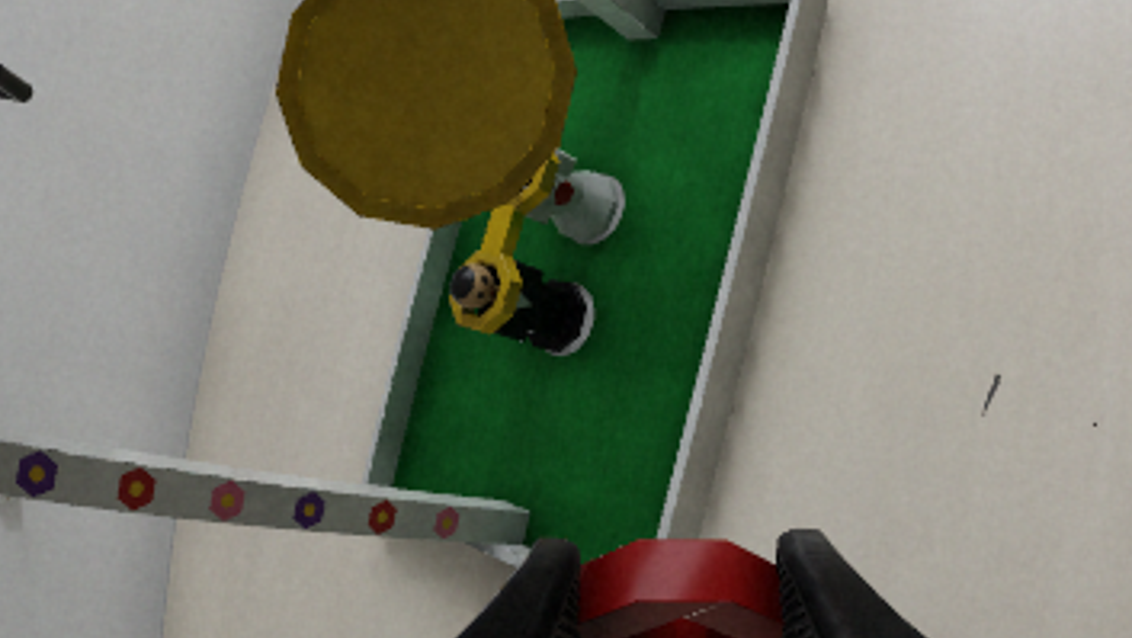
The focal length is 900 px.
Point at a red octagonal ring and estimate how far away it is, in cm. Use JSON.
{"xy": [697, 610], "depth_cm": 10.9}
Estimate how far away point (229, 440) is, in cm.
48.9
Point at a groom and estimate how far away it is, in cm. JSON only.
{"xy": [559, 312], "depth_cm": 34.8}
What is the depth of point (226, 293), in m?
0.53
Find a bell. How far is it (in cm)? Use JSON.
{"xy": [463, 56], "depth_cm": 20.3}
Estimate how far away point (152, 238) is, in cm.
49.3
